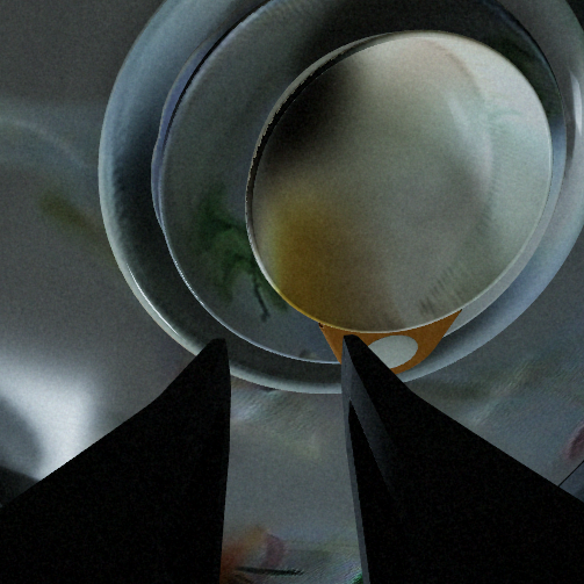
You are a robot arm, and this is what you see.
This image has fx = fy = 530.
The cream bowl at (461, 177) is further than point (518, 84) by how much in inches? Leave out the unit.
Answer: 2
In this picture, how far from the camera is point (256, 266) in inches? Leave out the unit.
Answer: 8
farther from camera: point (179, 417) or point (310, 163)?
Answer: point (310, 163)
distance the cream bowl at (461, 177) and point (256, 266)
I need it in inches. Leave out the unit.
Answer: 4
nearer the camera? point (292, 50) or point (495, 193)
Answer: point (292, 50)
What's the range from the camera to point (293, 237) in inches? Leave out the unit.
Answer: 8
